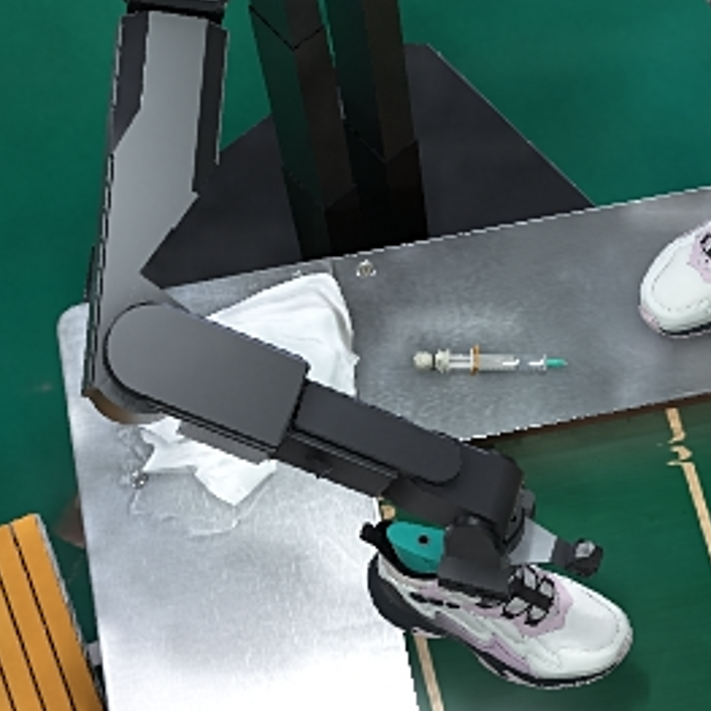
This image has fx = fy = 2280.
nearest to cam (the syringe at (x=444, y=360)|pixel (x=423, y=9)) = the syringe at (x=444, y=360)
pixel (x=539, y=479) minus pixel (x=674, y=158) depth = -1.0 m
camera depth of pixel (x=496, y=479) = 1.9 m
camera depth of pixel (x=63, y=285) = 3.3 m
